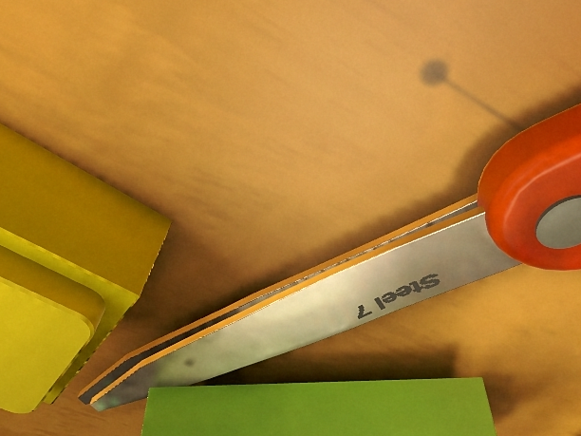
| Euclidean the yellow block @ (21,240)–the point at (331,241) | 1.9 inches |
| the point at (114,257) depth (from camera) | 2.9 inches |
| the yellow block @ (21,240) depth (from camera) | 2.6 inches |
| depth of the point at (94,82) | 2.9 inches |
| camera-to-point at (529,141) distance | 2.8 inches |
| sensor-to-point at (356,129) distance | 3.0 inches |
| the point at (290,164) depth (from camera) | 3.2 inches |
| the point at (331,241) range from camera | 3.5 inches |
